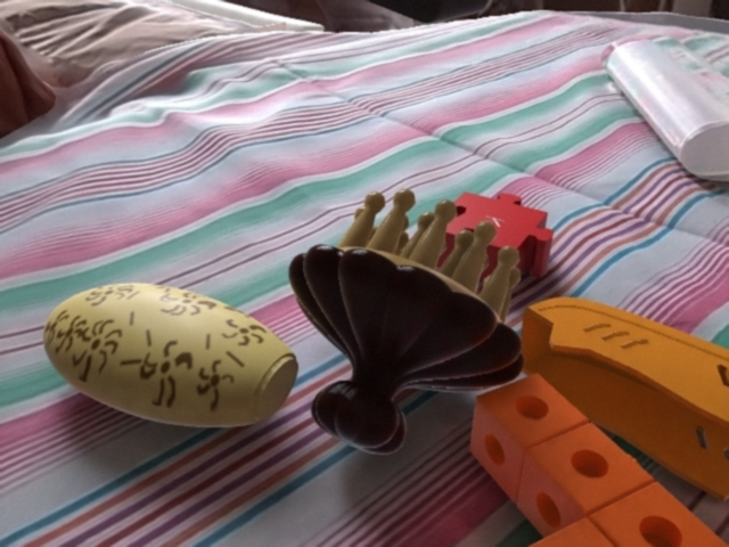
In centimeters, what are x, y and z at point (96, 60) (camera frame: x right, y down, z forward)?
(-18.5, -14.6, 46.5)

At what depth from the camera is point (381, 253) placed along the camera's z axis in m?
0.165

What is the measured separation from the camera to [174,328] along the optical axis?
7.16 inches

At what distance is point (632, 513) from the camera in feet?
0.461

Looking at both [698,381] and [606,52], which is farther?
[606,52]

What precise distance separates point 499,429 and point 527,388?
1.5 cm

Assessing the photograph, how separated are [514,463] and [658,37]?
38.5 centimetres

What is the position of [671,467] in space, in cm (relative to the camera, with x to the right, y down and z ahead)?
(7.9, 5.0, 17.5)

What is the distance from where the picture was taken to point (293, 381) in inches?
7.45

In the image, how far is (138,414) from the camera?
178 mm

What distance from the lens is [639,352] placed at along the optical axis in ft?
0.589

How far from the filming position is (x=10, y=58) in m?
0.395

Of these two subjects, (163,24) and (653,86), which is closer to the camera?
(653,86)

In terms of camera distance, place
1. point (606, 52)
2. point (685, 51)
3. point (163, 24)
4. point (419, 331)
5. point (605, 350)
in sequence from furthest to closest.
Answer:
point (163, 24) > point (606, 52) > point (685, 51) > point (605, 350) > point (419, 331)

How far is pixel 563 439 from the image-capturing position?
0.158m

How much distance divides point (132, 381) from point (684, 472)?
144 mm

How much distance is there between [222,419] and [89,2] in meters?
0.466
